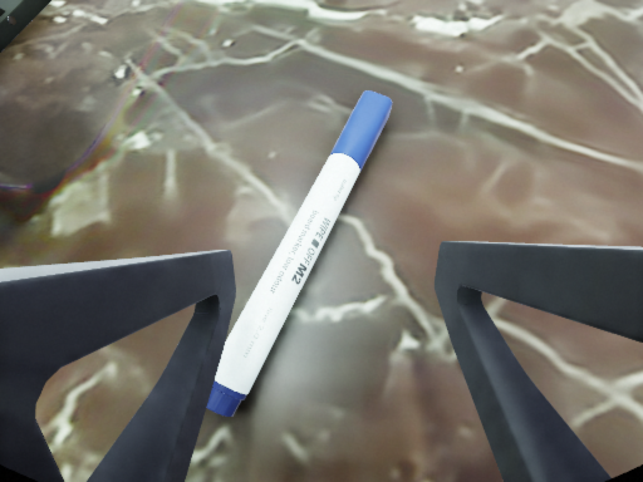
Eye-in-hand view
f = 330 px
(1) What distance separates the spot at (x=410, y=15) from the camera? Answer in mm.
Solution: Roughly 202 mm
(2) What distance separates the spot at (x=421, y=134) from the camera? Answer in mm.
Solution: Roughly 167 mm
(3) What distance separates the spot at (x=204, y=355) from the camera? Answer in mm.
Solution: Roughly 71 mm
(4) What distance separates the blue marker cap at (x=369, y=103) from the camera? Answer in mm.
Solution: Roughly 153 mm
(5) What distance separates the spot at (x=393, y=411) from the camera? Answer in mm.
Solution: Roughly 118 mm
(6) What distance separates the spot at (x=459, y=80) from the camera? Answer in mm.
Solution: Roughly 182 mm
